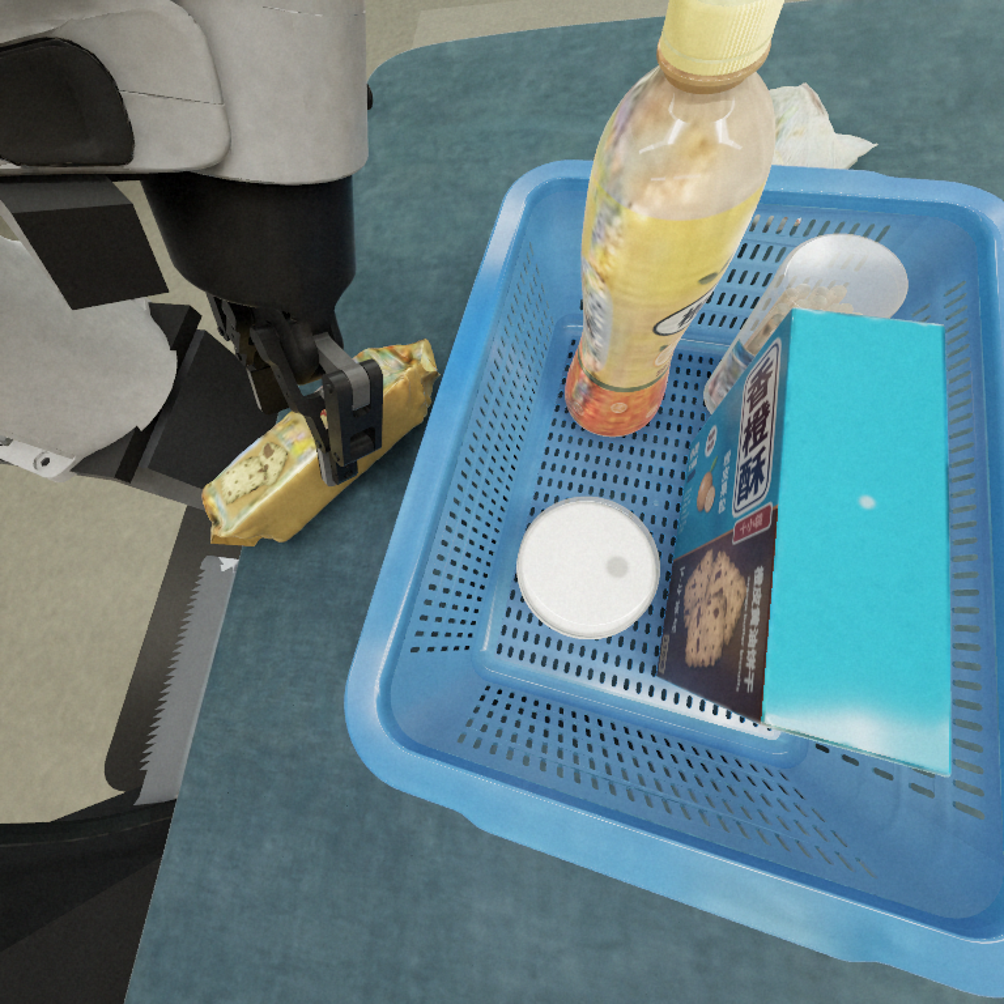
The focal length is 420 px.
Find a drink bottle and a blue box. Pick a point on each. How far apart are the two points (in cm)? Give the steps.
Drink bottle: at (689, 171), depth ~ 13.4 cm
Blue box: at (829, 468), depth ~ 15.0 cm
Gap in the image plane ~ 11.1 cm
Depth gap = 15.0 - 13.4 = 1.6 cm
Straight-line distance = sqrt(gap in the image plane**2 + depth gap**2) = sqrt(11.1**2 + 1.6**2) = 11.2 cm
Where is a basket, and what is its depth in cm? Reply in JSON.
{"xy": [898, 911], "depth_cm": 14.3}
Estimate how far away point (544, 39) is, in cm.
45.0
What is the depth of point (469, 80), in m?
0.45
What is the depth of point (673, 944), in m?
0.23
